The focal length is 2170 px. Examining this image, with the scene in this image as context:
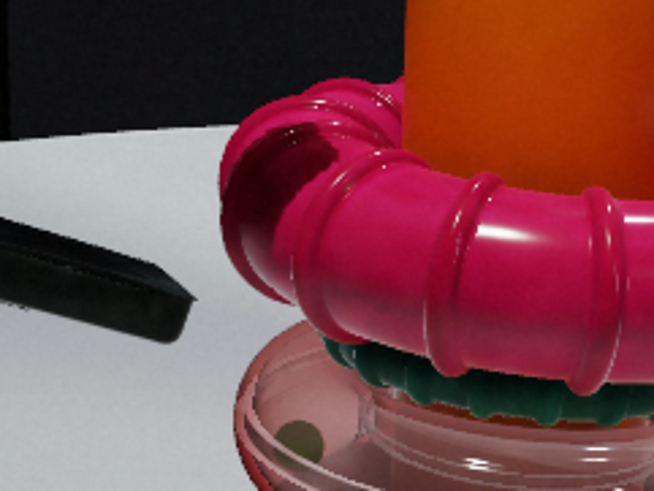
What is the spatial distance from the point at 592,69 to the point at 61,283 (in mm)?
76

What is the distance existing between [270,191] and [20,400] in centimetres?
29.7

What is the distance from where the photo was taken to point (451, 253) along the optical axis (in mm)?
270

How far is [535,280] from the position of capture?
270mm

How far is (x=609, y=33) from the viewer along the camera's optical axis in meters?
0.29

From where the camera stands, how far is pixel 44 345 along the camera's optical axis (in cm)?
62.4

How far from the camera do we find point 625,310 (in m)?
0.27

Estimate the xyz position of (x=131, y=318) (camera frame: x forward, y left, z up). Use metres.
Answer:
(0.279, 0.025, -0.009)

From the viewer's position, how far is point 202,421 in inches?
22.20

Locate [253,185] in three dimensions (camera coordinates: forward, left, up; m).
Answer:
(0.297, 0.010, 0.008)

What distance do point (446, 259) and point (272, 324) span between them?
1.261 feet

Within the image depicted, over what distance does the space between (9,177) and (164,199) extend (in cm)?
6.6

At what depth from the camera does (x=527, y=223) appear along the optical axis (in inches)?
10.74

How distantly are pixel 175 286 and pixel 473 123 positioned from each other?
0.05 meters

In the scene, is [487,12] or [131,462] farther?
[131,462]

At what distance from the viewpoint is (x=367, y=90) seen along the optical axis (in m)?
0.33

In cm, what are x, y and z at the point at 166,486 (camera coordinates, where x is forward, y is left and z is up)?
(51.7, 3.8, -5.7)

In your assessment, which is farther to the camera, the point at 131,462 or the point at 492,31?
the point at 131,462

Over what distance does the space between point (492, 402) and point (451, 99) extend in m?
0.04

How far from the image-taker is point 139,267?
29.1cm
